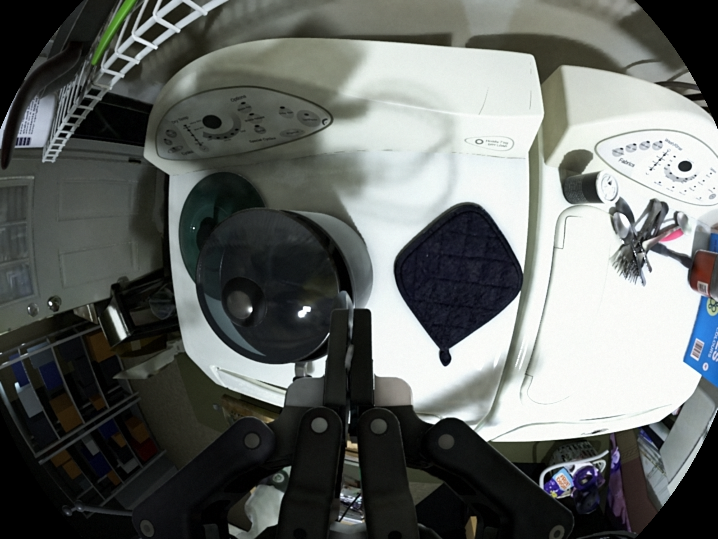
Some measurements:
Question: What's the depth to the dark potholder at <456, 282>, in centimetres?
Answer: 34.7

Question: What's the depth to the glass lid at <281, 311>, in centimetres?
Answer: 27.4

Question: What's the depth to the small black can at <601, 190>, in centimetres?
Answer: 21.0

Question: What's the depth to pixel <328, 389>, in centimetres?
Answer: 7.2

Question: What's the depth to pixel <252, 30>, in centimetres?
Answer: 38.7

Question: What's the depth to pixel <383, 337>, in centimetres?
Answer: 40.0

